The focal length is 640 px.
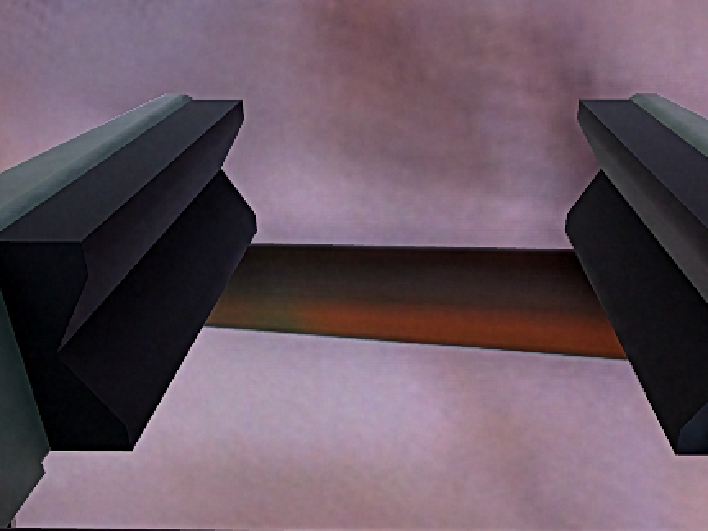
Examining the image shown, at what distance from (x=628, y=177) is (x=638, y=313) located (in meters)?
0.015

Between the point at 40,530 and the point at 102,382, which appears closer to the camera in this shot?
the point at 40,530

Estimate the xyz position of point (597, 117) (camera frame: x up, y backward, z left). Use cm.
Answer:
(2.0, -8.1, -3.2)

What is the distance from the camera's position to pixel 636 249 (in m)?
0.075

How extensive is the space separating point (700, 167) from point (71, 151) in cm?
6.6

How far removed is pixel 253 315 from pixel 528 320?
5.0 cm

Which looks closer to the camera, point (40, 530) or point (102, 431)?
point (40, 530)

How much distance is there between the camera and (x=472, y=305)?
99 mm

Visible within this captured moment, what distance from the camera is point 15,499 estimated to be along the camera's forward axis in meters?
0.057

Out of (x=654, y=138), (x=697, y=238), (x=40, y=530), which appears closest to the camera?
(x=40, y=530)

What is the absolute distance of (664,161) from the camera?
2.53 inches

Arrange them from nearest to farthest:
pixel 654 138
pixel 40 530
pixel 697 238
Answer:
pixel 40 530 < pixel 697 238 < pixel 654 138

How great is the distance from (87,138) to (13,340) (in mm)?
28

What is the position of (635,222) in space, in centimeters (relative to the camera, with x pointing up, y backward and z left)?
(0.6, -7.8, -3.6)

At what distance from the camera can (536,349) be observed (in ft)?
0.323

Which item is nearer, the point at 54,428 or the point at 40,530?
the point at 40,530

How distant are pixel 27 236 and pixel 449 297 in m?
0.063

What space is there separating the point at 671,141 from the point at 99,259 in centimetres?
6.1

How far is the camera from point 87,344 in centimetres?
6.1

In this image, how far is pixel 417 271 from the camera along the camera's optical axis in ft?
0.342

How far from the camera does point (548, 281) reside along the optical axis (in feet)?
0.311

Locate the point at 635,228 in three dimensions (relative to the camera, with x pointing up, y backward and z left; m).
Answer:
(0.005, -0.078, -0.035)

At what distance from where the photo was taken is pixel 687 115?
77mm
